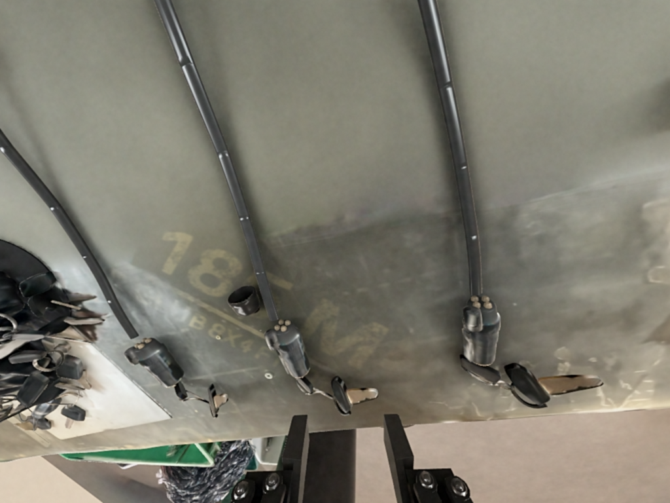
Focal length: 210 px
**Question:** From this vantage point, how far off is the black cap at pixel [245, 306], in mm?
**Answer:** About 144 millimeters

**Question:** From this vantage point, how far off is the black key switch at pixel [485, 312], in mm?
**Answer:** About 126 millimeters

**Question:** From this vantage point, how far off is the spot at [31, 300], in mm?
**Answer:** About 167 millimeters

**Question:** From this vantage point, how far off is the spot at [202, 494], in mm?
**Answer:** About 1100 millimeters

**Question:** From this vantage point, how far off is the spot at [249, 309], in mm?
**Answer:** About 147 millimeters

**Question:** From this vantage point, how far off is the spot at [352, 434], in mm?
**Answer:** About 369 millimeters

